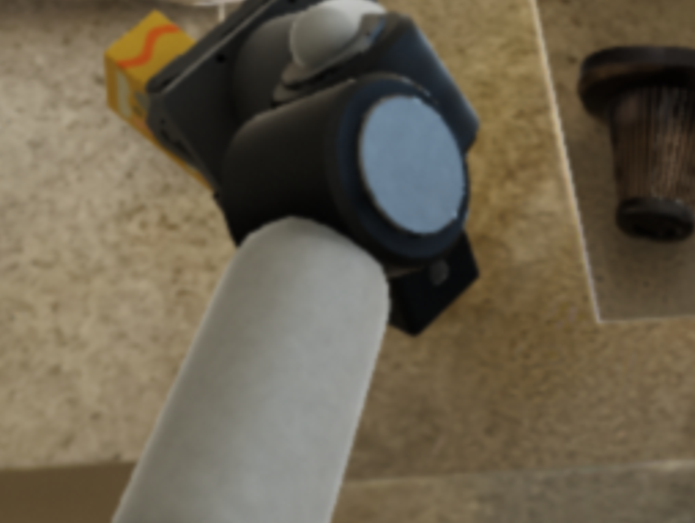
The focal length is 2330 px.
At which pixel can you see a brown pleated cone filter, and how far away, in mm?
(663, 162), 1329 mm

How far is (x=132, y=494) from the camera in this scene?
67.9cm

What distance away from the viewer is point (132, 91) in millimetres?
980

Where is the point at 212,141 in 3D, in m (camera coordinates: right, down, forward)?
(-0.052, -0.046, 0.887)

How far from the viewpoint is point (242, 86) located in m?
0.885

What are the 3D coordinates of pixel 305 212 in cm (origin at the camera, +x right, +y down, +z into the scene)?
(-1.3, -1.5, 72.6)

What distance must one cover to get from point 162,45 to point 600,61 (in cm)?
42.5

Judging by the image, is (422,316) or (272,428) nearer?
(272,428)

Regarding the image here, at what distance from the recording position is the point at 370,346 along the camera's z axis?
2.348 feet

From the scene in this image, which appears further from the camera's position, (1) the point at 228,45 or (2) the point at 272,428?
(1) the point at 228,45

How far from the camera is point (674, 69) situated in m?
1.322

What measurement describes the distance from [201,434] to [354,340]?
60 mm

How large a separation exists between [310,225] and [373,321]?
0.036m

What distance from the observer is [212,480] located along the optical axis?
0.667 meters

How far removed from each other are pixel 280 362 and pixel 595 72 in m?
0.686

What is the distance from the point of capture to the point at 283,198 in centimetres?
73.2

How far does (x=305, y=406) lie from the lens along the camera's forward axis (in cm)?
68.7

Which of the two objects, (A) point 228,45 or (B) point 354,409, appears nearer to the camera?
(B) point 354,409
